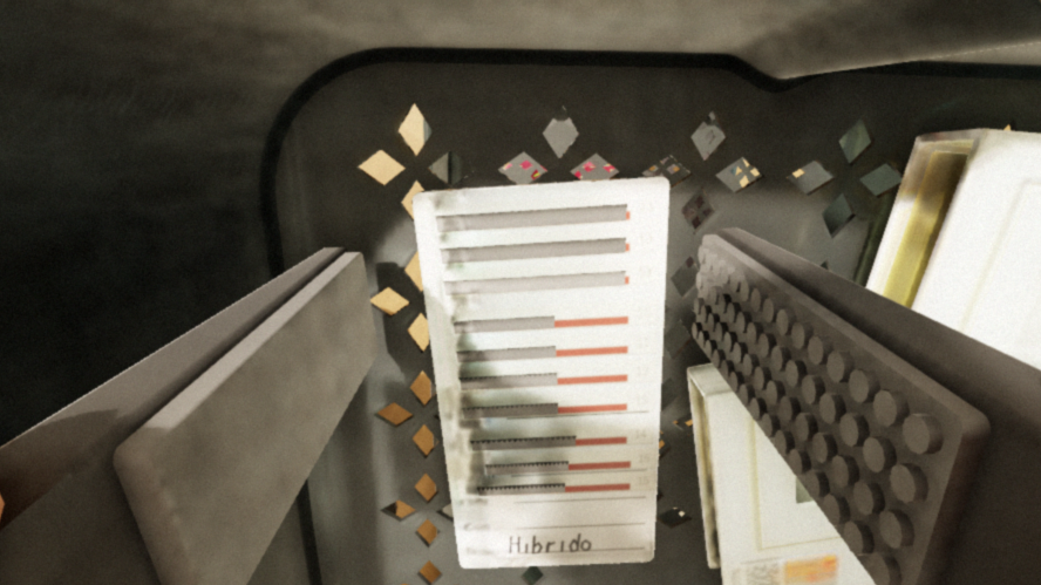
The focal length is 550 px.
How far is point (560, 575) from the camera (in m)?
0.15
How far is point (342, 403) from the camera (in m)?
0.09
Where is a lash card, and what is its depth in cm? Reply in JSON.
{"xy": [566, 461], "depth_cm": 13.1}
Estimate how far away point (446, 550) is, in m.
0.15
